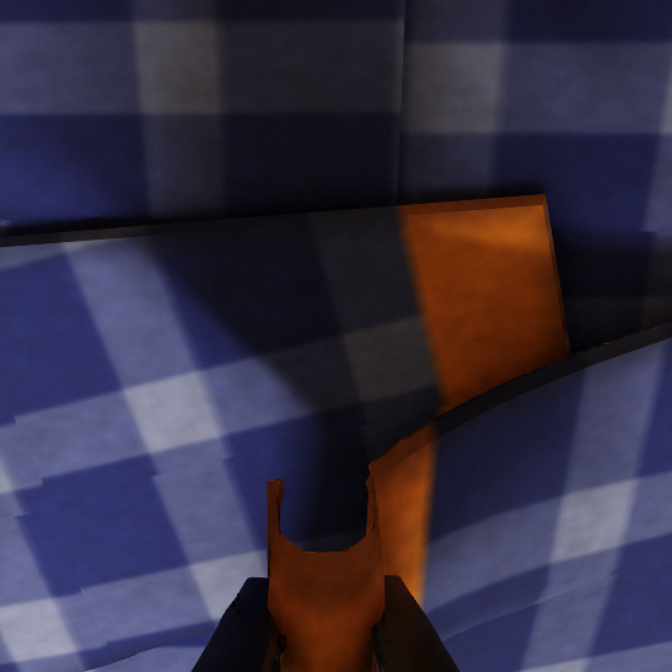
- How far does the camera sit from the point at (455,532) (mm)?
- ~107mm
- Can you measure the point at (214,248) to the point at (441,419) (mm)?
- ~45mm
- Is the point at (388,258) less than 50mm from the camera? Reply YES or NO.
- NO
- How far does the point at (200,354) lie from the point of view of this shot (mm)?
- ~122mm
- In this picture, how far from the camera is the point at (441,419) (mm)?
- ~98mm
